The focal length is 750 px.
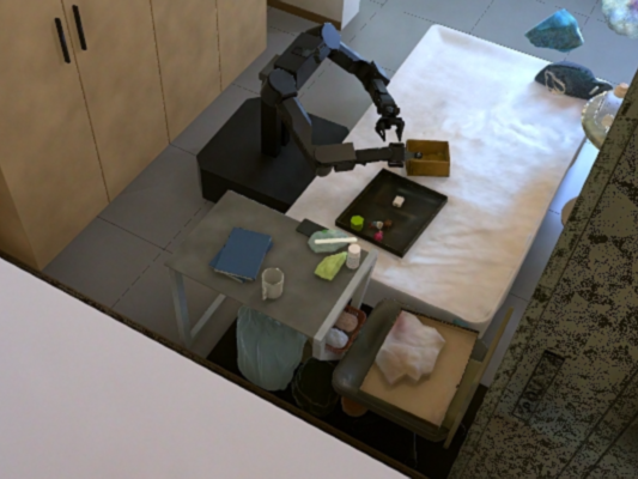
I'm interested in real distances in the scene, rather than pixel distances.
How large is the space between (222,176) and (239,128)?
34.1 centimetres

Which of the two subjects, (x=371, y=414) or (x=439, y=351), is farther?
(x=371, y=414)

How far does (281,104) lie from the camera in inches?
118.94

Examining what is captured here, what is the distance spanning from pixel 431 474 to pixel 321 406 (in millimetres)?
490

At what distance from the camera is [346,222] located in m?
3.18

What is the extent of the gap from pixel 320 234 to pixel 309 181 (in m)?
0.74

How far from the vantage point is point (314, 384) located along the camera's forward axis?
9.367 feet

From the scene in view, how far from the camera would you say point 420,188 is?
129.73 inches

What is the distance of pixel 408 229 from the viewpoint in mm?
3148

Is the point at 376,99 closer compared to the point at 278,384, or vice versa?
the point at 278,384

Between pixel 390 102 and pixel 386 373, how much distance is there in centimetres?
125.4

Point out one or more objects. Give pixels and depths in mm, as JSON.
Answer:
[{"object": "pale green bag", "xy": [326, 234], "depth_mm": 2813}, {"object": "black tray", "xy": [414, 193], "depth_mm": 3290}, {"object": "book", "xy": [241, 256], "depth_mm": 2707}, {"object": "red basket", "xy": [345, 347], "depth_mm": 2767}]

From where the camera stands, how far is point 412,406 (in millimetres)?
2594

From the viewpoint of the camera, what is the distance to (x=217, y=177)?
351.1 centimetres

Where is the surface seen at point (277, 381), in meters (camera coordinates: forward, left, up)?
(2.942, 0.165, -0.557)

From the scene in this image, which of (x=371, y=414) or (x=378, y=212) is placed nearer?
(x=371, y=414)

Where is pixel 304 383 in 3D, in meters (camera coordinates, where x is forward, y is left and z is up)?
(2.859, 0.055, -0.550)

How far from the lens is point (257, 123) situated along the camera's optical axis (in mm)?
3738
